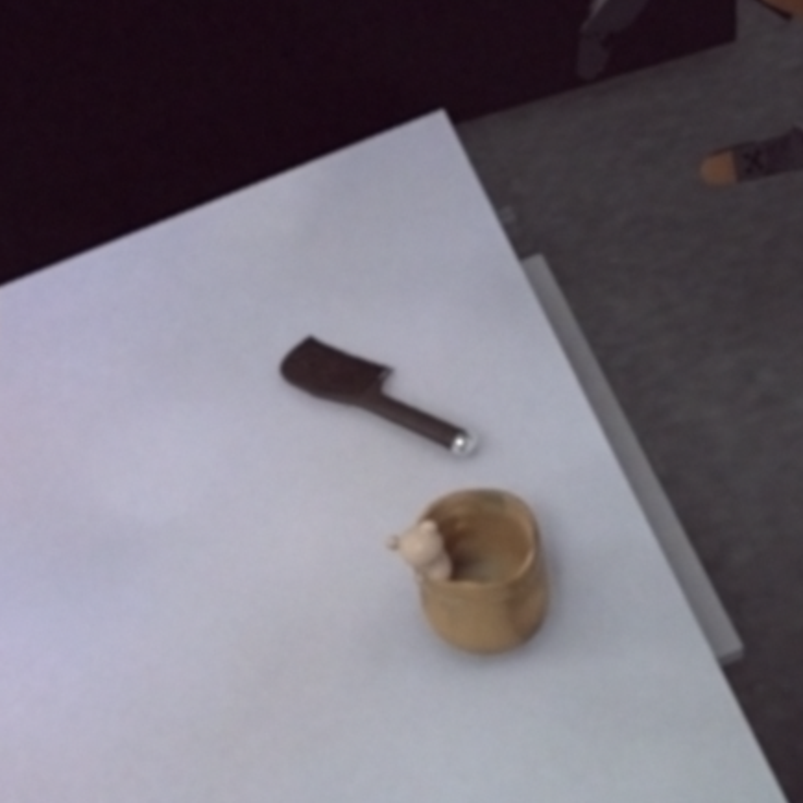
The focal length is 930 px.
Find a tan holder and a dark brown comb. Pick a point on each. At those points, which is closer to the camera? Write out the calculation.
Tan holder: pixel (475, 608), depth ≈ 53.9 cm
Dark brown comb: pixel (307, 375), depth ≈ 75.4 cm
Comparison: 53.9 < 75.4
Answer: tan holder
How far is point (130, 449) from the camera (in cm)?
76.9
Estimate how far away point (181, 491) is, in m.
0.726
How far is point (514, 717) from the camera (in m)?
0.549
